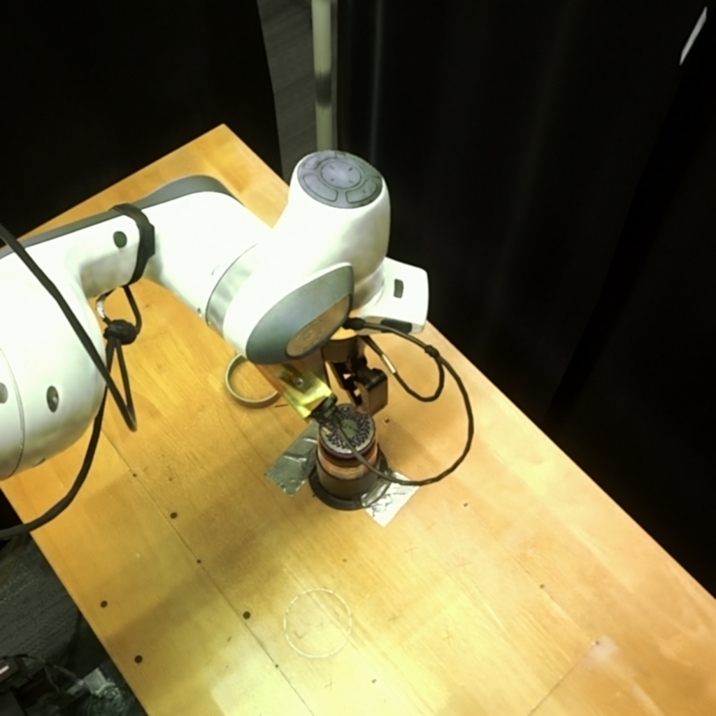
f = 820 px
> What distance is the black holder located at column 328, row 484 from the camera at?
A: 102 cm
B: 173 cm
A: 102 cm
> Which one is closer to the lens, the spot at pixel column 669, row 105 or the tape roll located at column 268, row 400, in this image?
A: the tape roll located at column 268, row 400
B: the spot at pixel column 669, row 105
B: the spot at pixel column 669, row 105
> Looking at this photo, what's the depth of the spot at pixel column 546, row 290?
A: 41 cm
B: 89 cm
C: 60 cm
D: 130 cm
D: 130 cm
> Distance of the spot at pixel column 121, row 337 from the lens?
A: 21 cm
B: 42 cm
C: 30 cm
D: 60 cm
D: 60 cm
